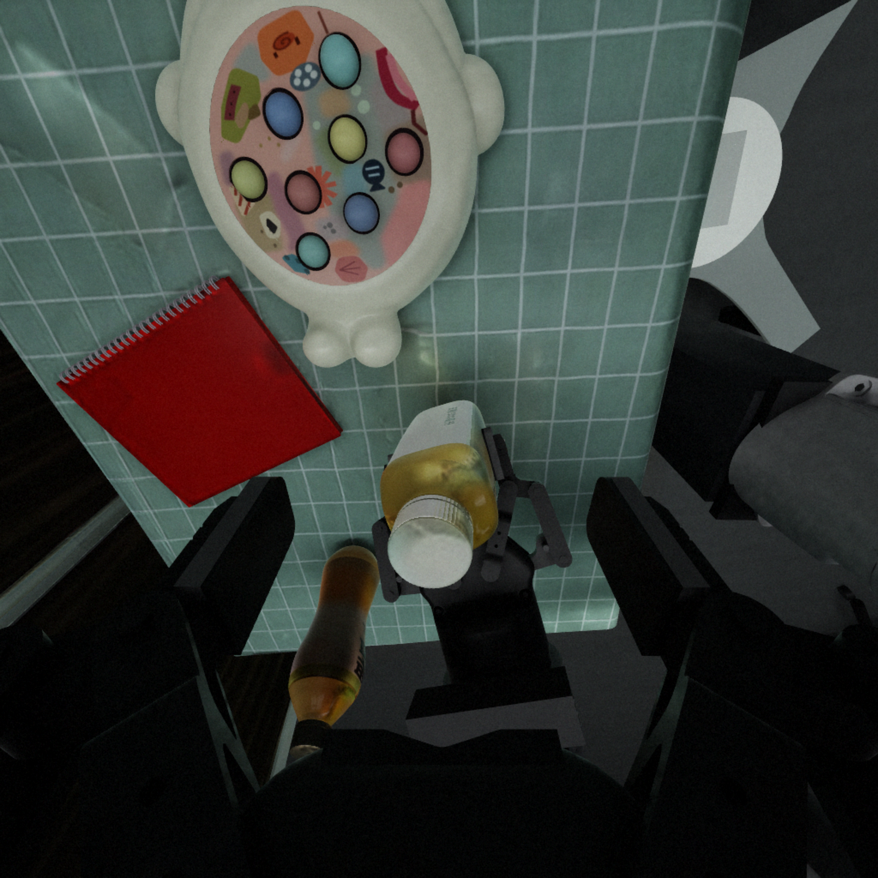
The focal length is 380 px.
Question: is the orange drink bottle at (x=321, y=660) thinner than 2 centimetres across
Return JSON.
Answer: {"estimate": false}

Question: How long do you think the orange drink bottle at (x=321, y=660) is, in cm? Return JSON.
Answer: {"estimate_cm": 17.1}

Question: I want the one farther from the camera, the yellow drink bottle at (x=444, y=460) or the orange drink bottle at (x=321, y=660). Return JSON.
Answer: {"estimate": "orange drink bottle"}

Question: Say how far the orange drink bottle at (x=321, y=660) is from the yellow drink bottle at (x=444, y=460). Measure in cm. Return JSON.
Answer: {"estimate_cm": 25.4}

Question: Find the distance between the red spiral notebook and the camera. Measure in cm. Return JSON.
Answer: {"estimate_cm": 37.7}

